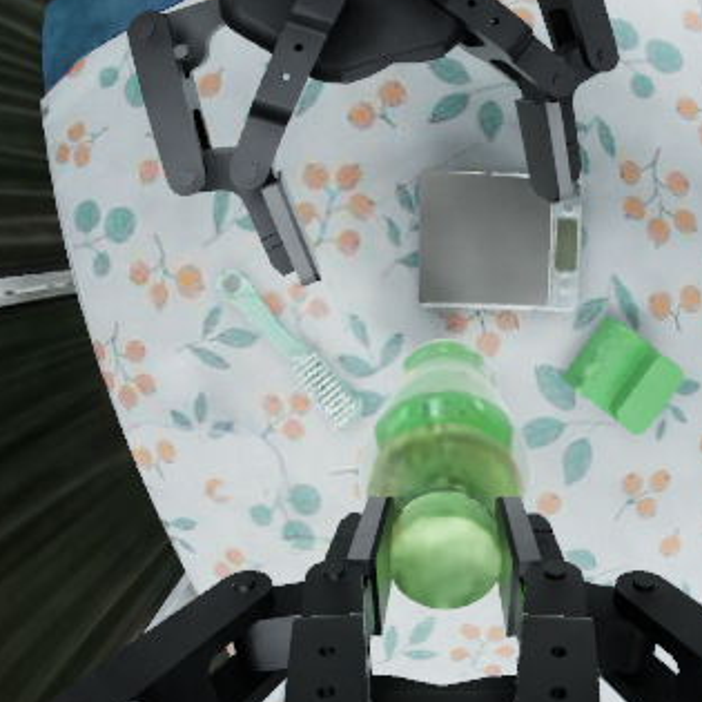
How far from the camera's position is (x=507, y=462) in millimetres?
151

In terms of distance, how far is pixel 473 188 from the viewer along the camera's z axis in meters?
0.358

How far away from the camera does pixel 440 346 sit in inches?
11.40

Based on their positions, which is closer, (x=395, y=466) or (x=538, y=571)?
(x=538, y=571)

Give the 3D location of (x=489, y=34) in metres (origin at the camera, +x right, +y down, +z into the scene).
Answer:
(0.035, -0.095, 0.131)

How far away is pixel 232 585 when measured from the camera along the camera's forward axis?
95mm

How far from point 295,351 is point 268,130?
0.278 m

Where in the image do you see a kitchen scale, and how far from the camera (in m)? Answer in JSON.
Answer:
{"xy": [513, 255], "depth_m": 0.360}

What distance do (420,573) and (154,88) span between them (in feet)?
0.506

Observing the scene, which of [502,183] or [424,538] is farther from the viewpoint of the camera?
[502,183]

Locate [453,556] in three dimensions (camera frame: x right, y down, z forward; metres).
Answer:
(0.025, 0.051, 0.120)

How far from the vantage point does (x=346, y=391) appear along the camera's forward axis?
41.2cm

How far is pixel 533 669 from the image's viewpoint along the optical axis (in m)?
0.060

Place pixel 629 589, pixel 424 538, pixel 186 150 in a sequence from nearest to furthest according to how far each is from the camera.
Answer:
pixel 629 589 → pixel 424 538 → pixel 186 150

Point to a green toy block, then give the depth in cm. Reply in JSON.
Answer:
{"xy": [611, 357], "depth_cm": 34.1}

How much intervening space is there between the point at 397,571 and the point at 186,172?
12.8 centimetres

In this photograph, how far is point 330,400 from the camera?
41.5 centimetres

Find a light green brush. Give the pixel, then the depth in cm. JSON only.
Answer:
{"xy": [342, 406], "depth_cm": 39.5}

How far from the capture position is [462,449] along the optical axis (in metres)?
0.148

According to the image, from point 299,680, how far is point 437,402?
0.115 meters
